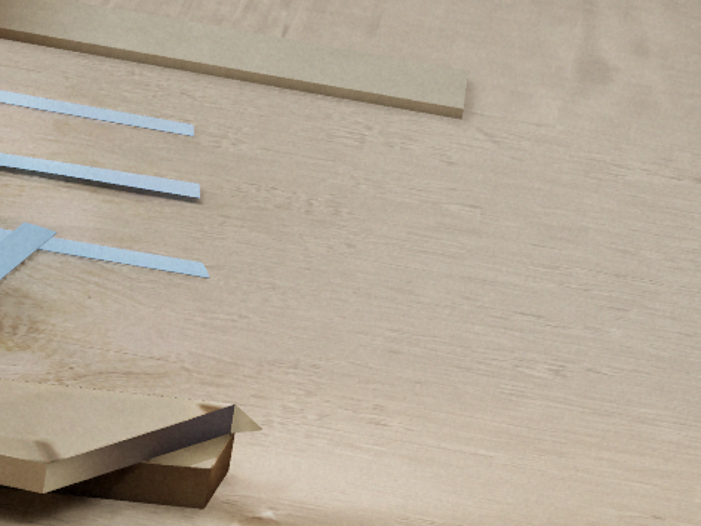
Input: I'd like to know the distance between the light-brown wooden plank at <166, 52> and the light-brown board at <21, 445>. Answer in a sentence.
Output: The direct distance between the light-brown wooden plank at <166, 52> and the light-brown board at <21, 445> works out to 118 centimetres.
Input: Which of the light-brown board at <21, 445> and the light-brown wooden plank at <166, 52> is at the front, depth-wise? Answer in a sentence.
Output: Of the light-brown board at <21, 445> and the light-brown wooden plank at <166, 52>, nearest the camera position is the light-brown board.
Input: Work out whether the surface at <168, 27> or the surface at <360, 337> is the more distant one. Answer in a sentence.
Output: Given the surface at <168, 27> and the surface at <360, 337>, the farther one from the lens is the surface at <168, 27>.
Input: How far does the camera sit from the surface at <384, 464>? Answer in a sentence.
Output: The z-distance from the camera to the surface at <384, 464> is 427 centimetres.
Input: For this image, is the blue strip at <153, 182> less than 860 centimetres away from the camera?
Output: Yes
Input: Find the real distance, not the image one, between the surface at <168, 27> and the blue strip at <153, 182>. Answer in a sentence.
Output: The surface at <168, 27> and the blue strip at <153, 182> sit about 46 centimetres from each other.
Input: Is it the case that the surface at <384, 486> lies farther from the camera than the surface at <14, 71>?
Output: No
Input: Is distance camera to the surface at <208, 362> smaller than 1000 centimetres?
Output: Yes
